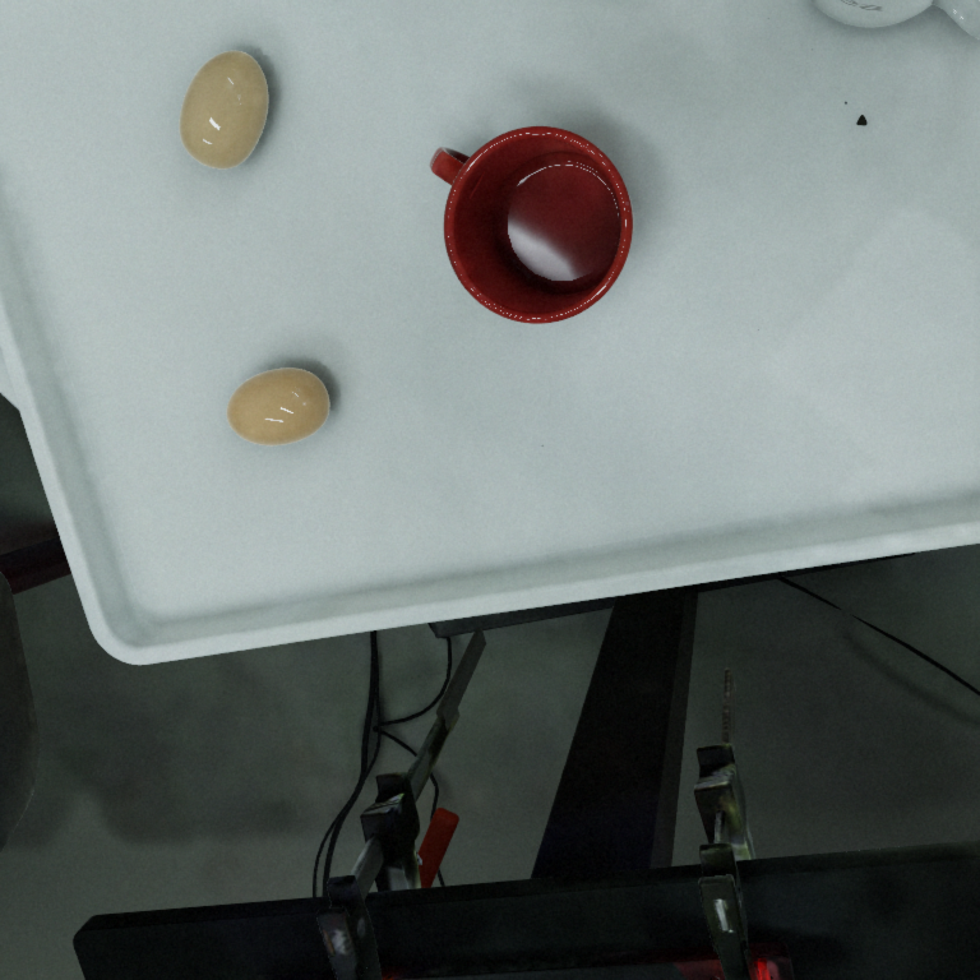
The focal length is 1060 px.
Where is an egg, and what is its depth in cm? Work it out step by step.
Pixel: (285, 414)
Opposite edges: (227, 420), (327, 394)
Size in the image = sqrt((327 - 227)^2 + (420 - 394)^2) = 103 px
Physical size: about 6.1 cm
Distance from the camera = focal length * physical size / size in the image = 1060 * 6.1 / 103 = 62.8 cm
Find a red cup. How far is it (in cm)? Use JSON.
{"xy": [508, 217], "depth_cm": 58.9}
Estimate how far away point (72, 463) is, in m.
0.678
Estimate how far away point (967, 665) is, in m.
1.336
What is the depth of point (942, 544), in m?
0.561
